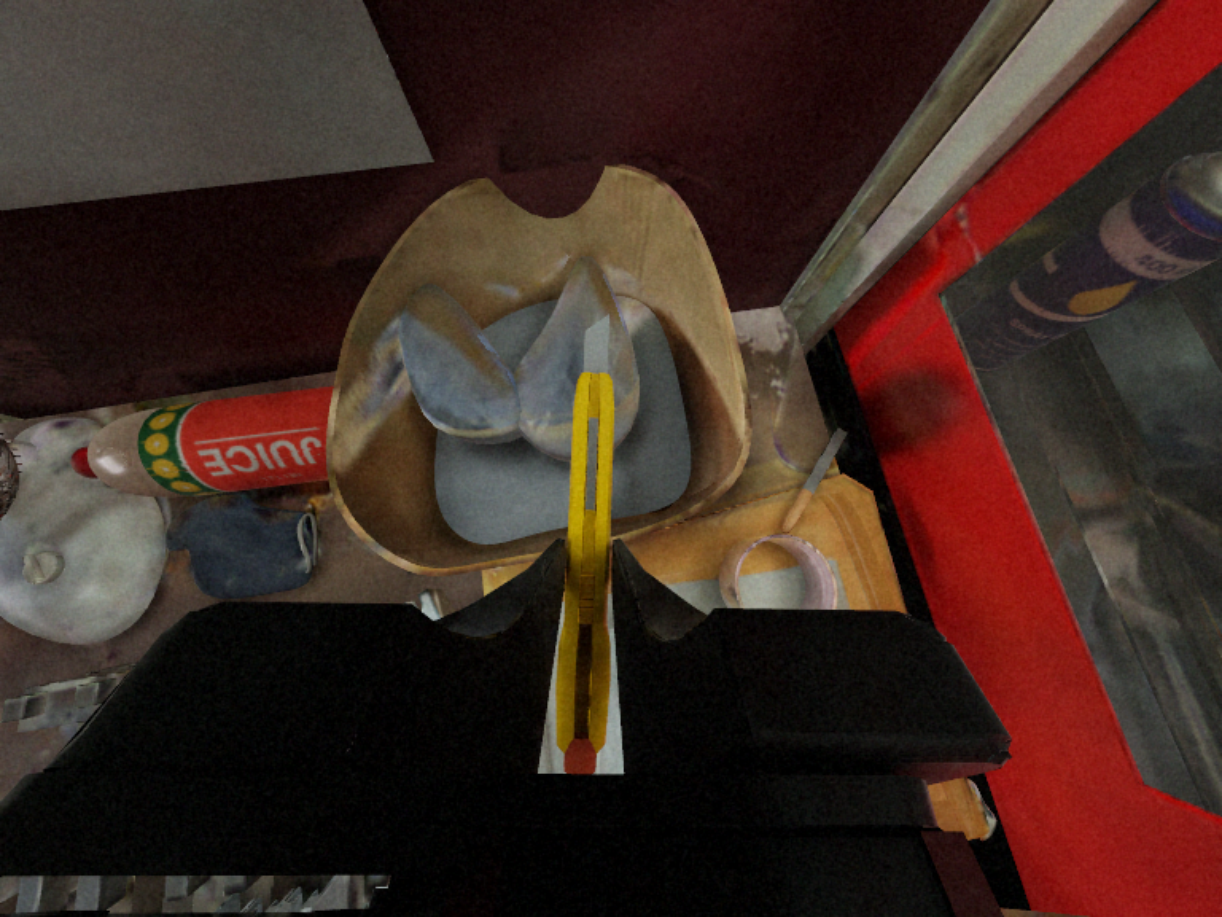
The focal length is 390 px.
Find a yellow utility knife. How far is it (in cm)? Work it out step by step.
Position in the image: (587, 663)
Edge pixels: (582, 732), (587, 329)
Size in the image = √((587 − 582)² + (732 − 329)²) = 403 px
Real size ≈ 15.0 cm
Depth = focal length × real size ÷ size in the image = 390 × 15.0 ÷ 403 = 14.5 cm
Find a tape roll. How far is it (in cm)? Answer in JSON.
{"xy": [810, 559], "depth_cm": 35.2}
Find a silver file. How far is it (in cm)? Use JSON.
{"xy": [813, 481], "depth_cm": 39.5}
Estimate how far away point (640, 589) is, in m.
0.091
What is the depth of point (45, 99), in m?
0.185
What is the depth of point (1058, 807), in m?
0.289
